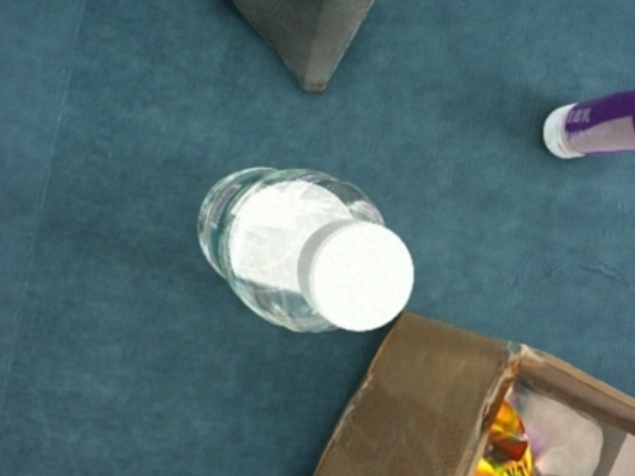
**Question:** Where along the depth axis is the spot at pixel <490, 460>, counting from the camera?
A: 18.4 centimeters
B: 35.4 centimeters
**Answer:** B: 35.4 centimeters

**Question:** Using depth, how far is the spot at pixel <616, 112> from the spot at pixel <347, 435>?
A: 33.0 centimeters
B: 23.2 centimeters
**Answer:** B: 23.2 centimeters

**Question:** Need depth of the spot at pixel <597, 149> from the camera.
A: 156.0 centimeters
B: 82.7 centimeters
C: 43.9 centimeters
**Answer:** C: 43.9 centimeters

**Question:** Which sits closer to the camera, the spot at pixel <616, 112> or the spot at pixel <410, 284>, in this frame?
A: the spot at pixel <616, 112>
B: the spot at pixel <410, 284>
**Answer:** B: the spot at pixel <410, 284>

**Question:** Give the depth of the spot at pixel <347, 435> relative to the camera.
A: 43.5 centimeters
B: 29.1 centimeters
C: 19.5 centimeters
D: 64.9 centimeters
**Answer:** A: 43.5 centimeters

